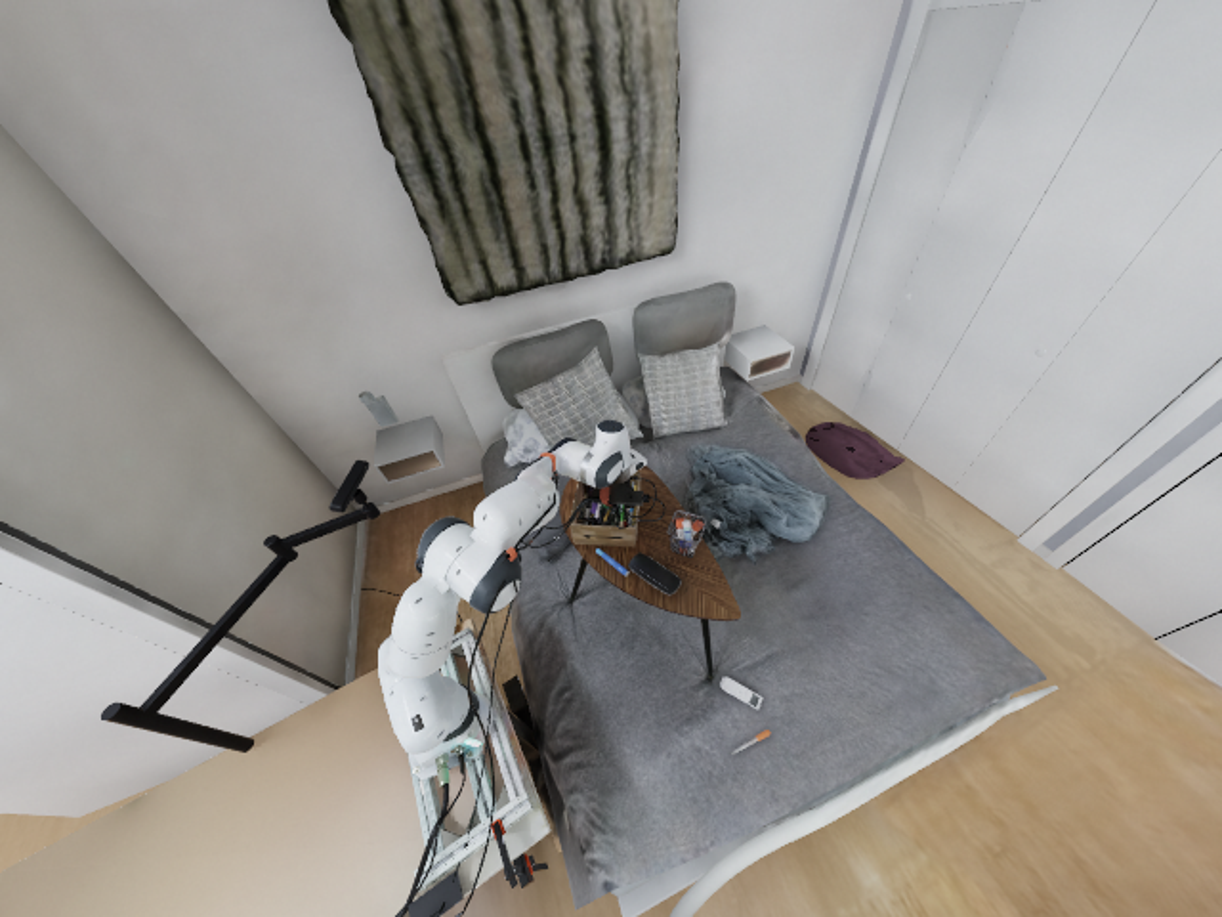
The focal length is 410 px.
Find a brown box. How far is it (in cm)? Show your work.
Pixel: (587, 533)
Endpoints: (571, 532), (637, 532)
Apparent size = 637 - 571 = 66 px
True size ~ 20.3 cm
Depth = focal length * true size / apparent size = 410 * 20.3 / 66 = 126.1 cm
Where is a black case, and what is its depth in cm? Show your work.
Pixel: (657, 577)
Endpoints: (632, 558), (677, 588)
Apparent size = sqrt((677 - 632)**2 + (588 - 558)**2) = 54 px
True size ~ 15.6 cm
Depth = focal length * true size / apparent size = 410 * 15.6 / 54 = 118.4 cm
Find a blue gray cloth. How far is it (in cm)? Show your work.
Pixel: (741, 520)
Endpoints: (683, 477), (797, 542)
Apparent size = sqrt((797 - 683)**2 + (542 - 477)**2) = 131 px
True size ~ 58.0 cm
Depth = focal length * true size / apparent size = 410 * 58.0 / 131 = 181.5 cm
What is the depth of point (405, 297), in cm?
190.1
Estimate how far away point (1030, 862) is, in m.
1.364
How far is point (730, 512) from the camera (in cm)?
182.4
